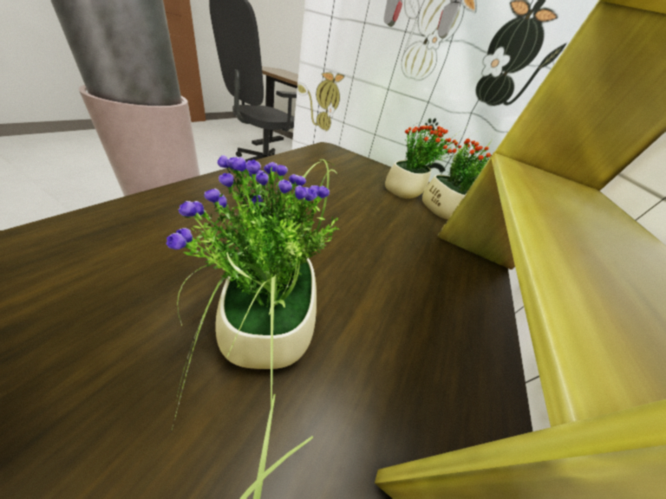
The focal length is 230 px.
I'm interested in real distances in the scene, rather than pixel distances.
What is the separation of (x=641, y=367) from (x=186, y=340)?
0.30 meters

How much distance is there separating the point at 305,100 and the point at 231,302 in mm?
821

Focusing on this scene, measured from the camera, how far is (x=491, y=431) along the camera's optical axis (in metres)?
0.21

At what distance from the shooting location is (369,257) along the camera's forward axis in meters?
0.37

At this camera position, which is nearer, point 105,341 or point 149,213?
point 105,341

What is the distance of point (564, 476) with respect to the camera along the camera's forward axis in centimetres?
6.9

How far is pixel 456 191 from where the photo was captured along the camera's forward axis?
1.678 ft

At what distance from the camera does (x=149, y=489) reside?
0.15 meters

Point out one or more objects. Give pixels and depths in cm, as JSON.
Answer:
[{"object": "red flowered plant", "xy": [402, 179], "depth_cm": 54.5}]

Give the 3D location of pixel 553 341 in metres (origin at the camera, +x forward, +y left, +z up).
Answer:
(0.090, -0.087, -0.037)

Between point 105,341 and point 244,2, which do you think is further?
point 244,2

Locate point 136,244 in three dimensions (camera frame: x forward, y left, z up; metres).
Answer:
(0.290, 0.252, 0.006)

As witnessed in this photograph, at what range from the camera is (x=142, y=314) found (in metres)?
0.23

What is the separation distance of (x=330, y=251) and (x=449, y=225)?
0.25m

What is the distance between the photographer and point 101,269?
0.25 meters

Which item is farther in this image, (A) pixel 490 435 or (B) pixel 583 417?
(A) pixel 490 435

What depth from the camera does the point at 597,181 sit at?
0.32 metres

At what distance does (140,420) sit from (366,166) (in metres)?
0.69
